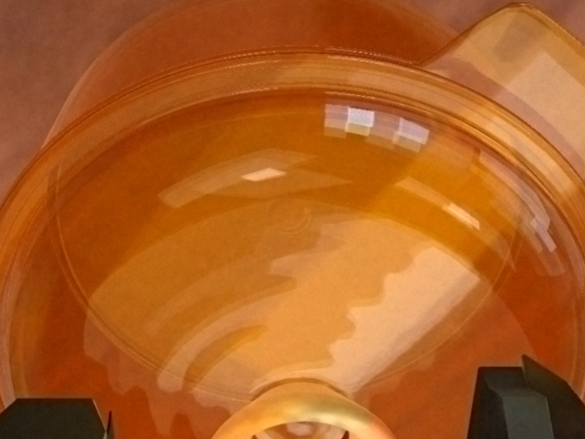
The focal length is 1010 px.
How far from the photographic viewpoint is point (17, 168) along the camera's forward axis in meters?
0.166

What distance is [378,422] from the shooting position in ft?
0.377

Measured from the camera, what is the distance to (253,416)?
4.45 inches

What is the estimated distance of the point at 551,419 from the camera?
107 mm

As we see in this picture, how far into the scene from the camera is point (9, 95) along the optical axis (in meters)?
0.159

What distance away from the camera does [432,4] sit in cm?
15.3

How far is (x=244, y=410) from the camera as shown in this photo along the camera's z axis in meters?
0.114

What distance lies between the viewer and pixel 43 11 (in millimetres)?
152

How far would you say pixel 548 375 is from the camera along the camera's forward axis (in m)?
0.115
